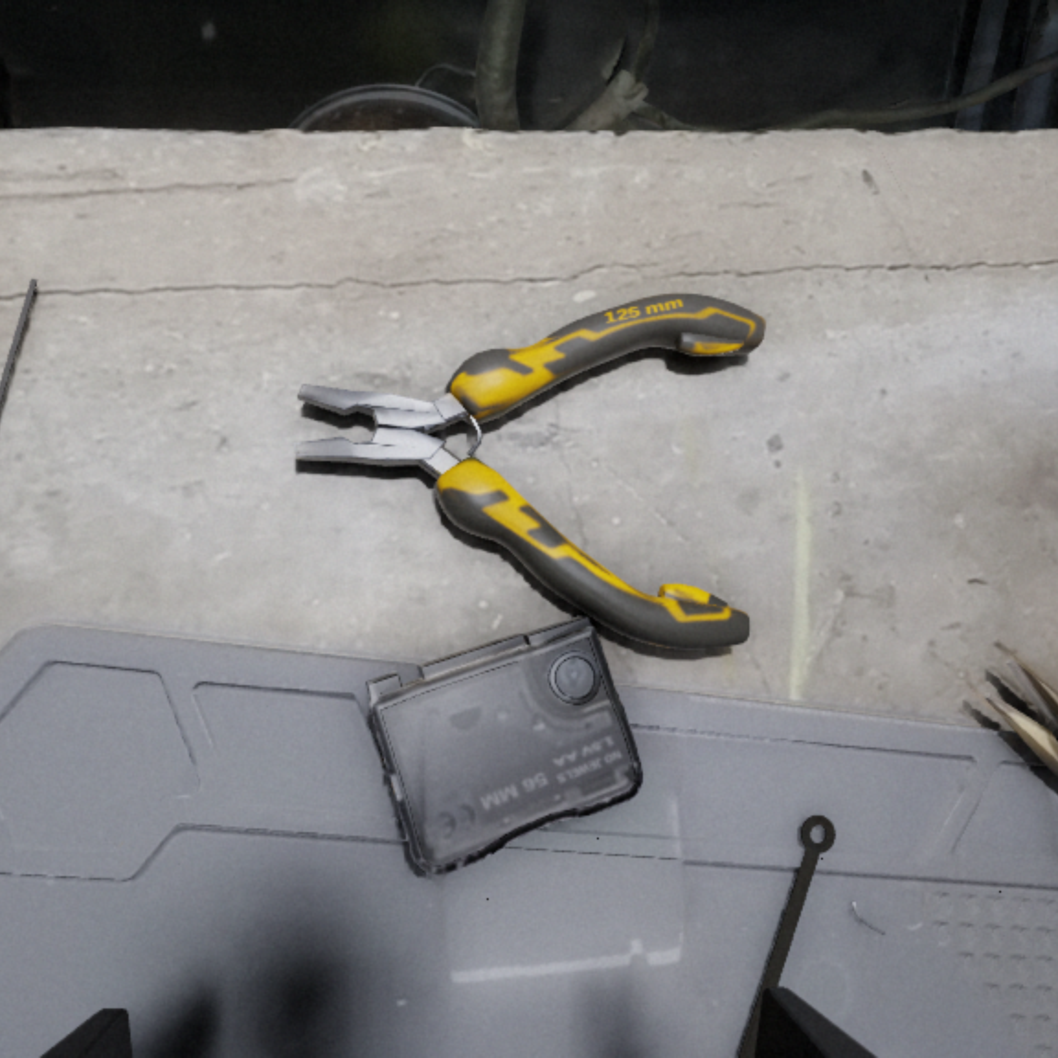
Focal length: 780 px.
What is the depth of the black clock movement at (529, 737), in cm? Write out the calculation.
Physical size ≈ 5.8 cm
Opposite edges: (391, 781), (624, 708)
Size in the image = √((624 − 391)² + (781 − 708)²) = 244 px
Depth = focal length × physical size ÷ size in the image = 780 × 5.8 ÷ 244 = 18.5 cm
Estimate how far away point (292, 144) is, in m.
0.213
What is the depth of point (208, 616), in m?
0.194
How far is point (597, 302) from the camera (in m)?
0.223
